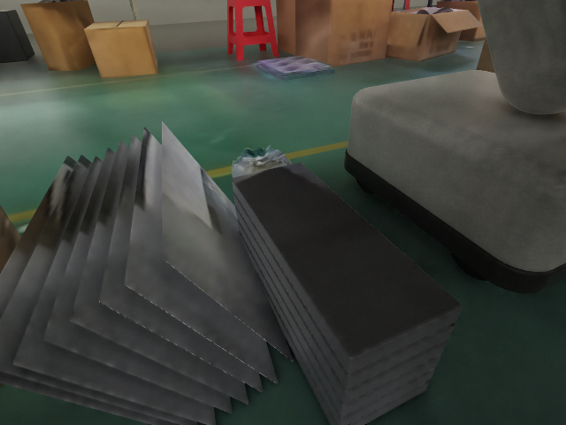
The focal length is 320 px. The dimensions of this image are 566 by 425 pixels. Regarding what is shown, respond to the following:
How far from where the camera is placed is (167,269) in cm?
39.7

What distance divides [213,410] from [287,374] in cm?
12.0

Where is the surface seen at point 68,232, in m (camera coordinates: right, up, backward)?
(-0.293, -0.027, -0.440)

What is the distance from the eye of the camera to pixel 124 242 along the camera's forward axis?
39.8cm

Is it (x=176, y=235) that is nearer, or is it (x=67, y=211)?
(x=176, y=235)

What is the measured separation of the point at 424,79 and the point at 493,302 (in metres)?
0.61

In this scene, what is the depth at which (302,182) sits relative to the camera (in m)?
0.61

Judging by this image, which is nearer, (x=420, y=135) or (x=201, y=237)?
(x=201, y=237)

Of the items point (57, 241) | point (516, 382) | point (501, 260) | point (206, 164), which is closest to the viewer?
point (57, 241)

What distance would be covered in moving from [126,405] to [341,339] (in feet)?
0.86

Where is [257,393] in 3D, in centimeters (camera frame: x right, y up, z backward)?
(-3.8, -27.4, -48.8)

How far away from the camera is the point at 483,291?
633 millimetres

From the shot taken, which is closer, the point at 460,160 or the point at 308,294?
the point at 308,294

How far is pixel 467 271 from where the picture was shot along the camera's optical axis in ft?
2.17

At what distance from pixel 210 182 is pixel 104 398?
0.49 meters

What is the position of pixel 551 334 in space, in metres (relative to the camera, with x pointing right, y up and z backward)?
(0.461, -0.209, -0.553)

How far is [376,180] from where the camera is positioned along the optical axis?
2.675 feet

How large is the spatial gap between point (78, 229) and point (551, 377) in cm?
74.0

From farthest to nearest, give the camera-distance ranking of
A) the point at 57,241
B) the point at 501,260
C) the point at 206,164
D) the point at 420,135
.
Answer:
1. the point at 206,164
2. the point at 420,135
3. the point at 501,260
4. the point at 57,241

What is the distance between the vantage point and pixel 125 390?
1.186ft

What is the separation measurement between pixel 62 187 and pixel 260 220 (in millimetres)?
351

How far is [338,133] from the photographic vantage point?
4.360 feet

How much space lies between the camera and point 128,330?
34.9 cm
